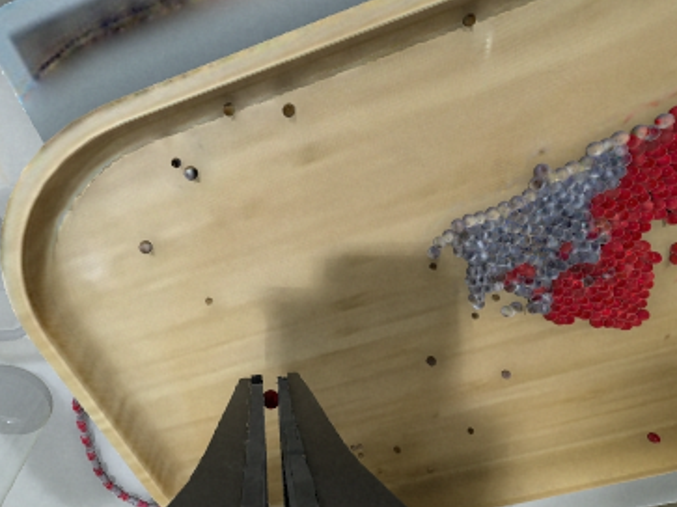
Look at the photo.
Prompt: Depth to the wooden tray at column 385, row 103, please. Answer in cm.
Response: 11.6

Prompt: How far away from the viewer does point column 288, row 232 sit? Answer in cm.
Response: 12.9

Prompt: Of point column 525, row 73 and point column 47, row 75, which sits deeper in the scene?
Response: point column 525, row 73

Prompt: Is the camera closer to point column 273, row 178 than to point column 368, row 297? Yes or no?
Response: Yes

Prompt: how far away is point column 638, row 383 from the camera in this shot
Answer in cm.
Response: 19.2

